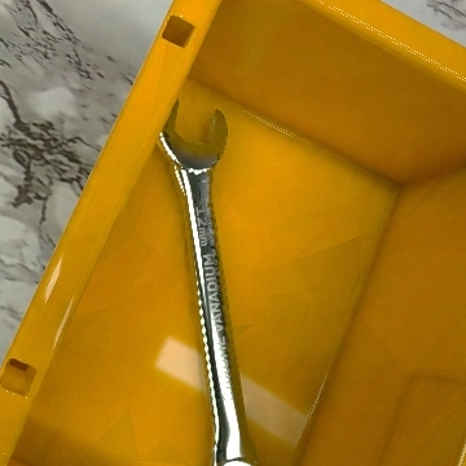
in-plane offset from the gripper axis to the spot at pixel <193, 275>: right: 0.9 cm / down: 5.3 cm
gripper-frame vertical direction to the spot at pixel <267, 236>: down
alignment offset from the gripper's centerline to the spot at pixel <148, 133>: left: 0.7 cm / up: 1.6 cm
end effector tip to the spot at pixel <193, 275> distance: 14.3 cm
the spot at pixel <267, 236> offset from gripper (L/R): right: 3.7 cm
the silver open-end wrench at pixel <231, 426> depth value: 23.5 cm
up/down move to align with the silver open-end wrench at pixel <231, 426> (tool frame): down: 9.5 cm
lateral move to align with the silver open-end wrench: right: 2.2 cm
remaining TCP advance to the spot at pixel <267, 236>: 14.8 cm
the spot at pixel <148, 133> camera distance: 16.3 cm
